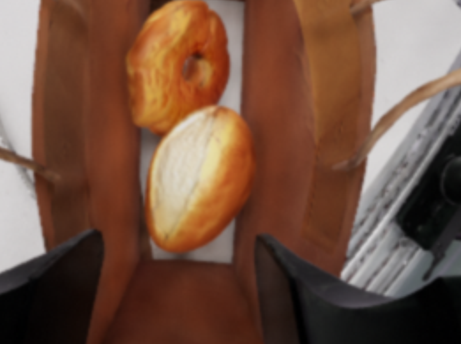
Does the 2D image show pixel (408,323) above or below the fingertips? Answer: Below.
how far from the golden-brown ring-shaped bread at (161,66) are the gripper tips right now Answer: 18.9 cm.
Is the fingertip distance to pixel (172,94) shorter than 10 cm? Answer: No.
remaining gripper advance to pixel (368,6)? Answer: 7.2 cm.
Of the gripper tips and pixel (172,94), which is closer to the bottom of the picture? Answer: The gripper tips.
